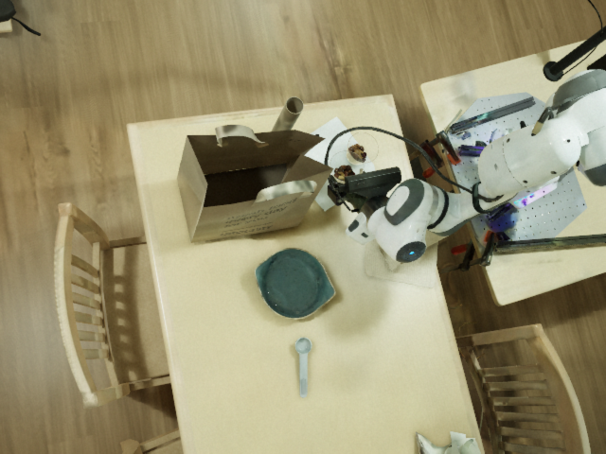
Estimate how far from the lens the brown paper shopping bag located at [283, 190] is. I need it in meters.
1.21
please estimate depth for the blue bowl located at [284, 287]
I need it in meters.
1.58
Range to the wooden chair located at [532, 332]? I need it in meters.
1.63
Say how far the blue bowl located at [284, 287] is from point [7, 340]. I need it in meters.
1.13
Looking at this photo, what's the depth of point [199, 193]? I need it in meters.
1.45
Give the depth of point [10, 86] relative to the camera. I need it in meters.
2.31
